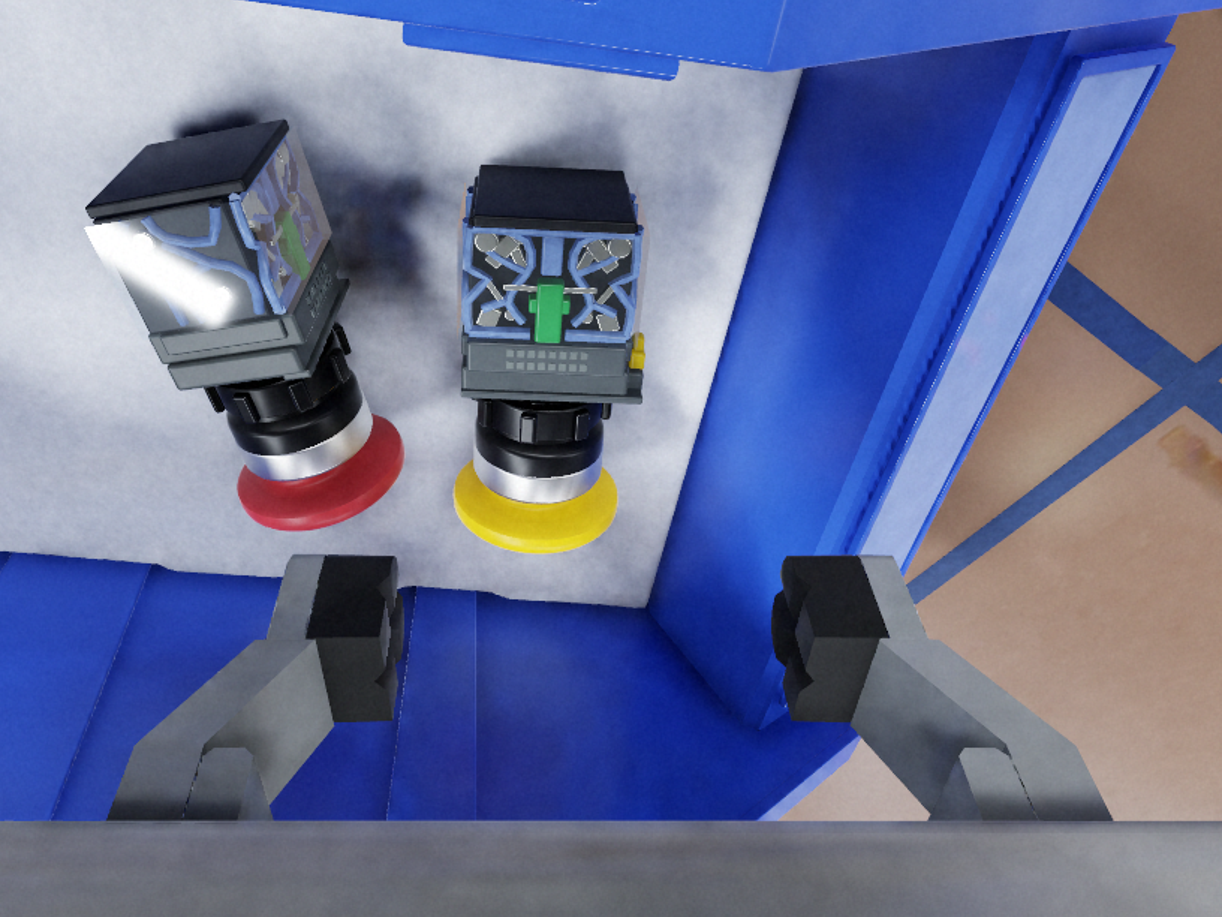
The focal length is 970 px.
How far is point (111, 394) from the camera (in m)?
0.235
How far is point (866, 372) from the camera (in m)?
0.191
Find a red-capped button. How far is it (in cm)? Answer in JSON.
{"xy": [241, 328], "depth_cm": 18.1}
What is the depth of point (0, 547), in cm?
26.1
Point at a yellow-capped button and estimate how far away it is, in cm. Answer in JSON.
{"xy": [527, 318], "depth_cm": 18.8}
